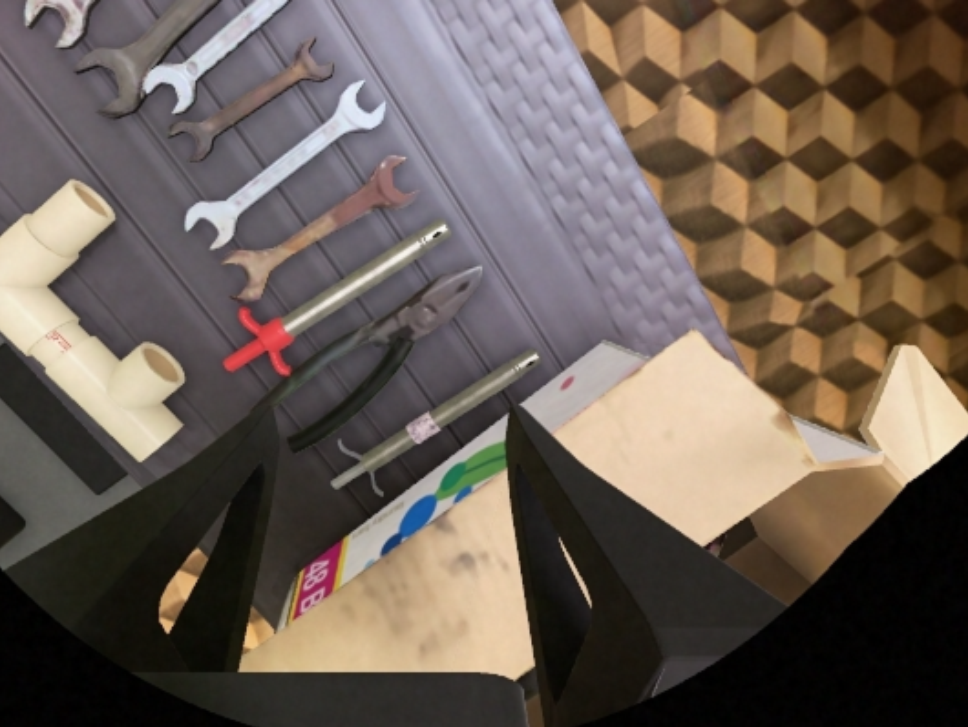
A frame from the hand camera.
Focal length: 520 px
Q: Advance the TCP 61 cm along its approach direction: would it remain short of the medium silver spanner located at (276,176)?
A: No
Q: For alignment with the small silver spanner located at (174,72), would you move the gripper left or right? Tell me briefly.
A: From what I can see, left.
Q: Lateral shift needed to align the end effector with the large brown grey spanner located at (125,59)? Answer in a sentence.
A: It comes to 17.0 cm left.
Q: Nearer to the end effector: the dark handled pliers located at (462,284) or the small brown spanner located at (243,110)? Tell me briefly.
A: Looks like the dark handled pliers.
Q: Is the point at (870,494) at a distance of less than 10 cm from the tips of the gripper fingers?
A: No
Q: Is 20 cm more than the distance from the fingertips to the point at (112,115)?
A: No
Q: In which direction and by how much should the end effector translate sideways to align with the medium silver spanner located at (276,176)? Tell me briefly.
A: Close to 8.4 cm left.
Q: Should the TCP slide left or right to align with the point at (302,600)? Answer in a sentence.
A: For the point at (302,600), it's left.
